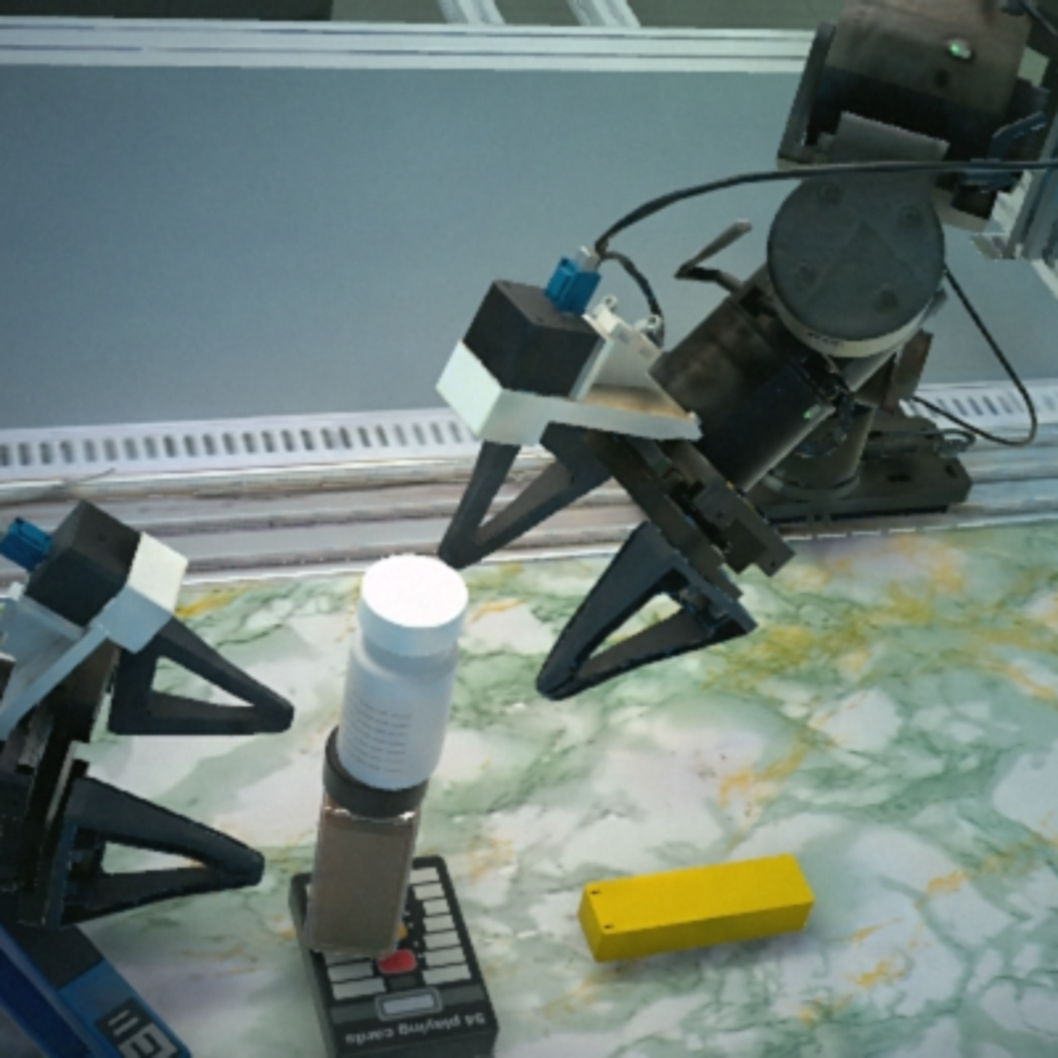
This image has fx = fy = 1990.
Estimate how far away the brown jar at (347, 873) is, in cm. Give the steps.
Real span: about 4.0 cm
Endpoints: (312, 869), (409, 882)
Span in the image = sqrt((409 - 312)^2 + (882 - 869)^2) = 98 px
Distance from the camera = focal length * real span / span in the image = 1990 * 4.0 / 98 = 81.2 cm
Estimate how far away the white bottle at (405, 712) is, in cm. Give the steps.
Real span: about 4.1 cm
Endpoints: (341, 703), (449, 718)
Span in the image = sqrt((449 - 341)^2 + (718 - 703)^2) = 109 px
Distance from the camera = focal length * real span / span in the image = 1990 * 4.1 / 109 = 74.9 cm
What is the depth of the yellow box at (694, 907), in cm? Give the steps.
Real span: about 10.7 cm
Endpoints: (579, 925), (808, 890)
Span in the image = sqrt((808 - 579)^2 + (925 - 890)^2) = 232 px
Distance from the camera = focal length * real span / span in the image = 1990 * 10.7 / 232 = 91.8 cm
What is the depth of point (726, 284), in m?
0.729
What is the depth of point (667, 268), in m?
1.321
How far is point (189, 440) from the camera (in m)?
1.102
